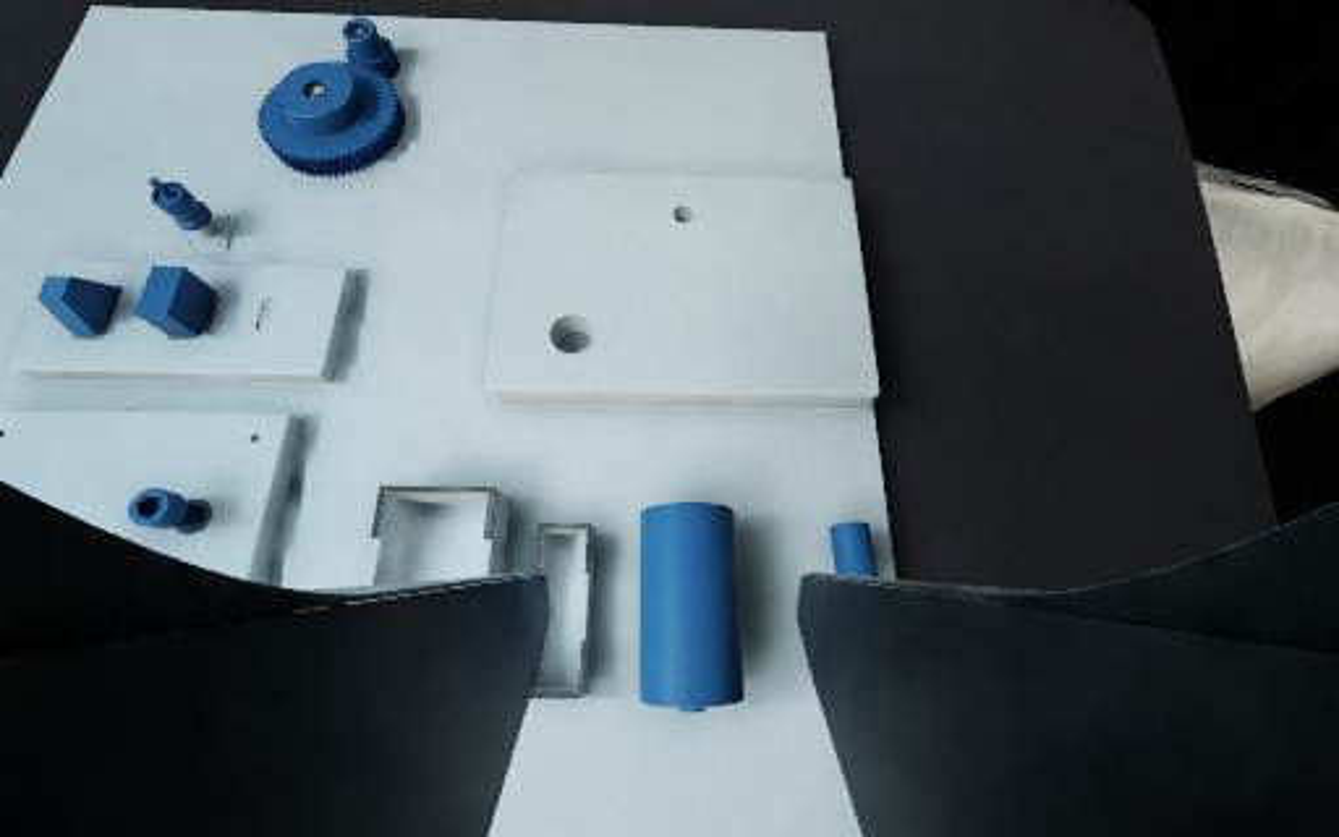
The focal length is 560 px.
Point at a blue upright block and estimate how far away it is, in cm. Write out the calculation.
Position in the image: (79, 304)
Edge pixels: (68, 330), (80, 279)
Size in the image = √((80 − 68)² + (330 − 279)²) = 52 px
True size ≈ 2.0 cm
Distance = focal length × true size ÷ size in the image = 560 × 2.0 ÷ 52 = 21.5 cm
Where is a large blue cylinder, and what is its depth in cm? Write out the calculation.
Position in the image: (699, 647)
Edge pixels: (691, 502), (691, 710)
Size in the image = 710 − 502 = 208 px
True size ≈ 5.9 cm
Distance = focal length × true size ÷ size in the image = 560 × 5.9 ÷ 208 = 15.9 cm
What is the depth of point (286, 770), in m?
0.039
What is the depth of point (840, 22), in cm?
31.2
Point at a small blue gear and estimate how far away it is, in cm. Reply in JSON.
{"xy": [362, 51], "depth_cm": 26.3}
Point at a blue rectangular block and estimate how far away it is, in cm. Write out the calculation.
Position in the image: (192, 299)
Edge pixels: (164, 331), (188, 269)
Size in the image = √((188 − 164)² + (331 − 269)²) = 66 px
True size ≈ 2.5 cm
Distance = focal length × true size ÷ size in the image = 560 × 2.5 ÷ 66 = 21.2 cm
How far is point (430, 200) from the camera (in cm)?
25.4
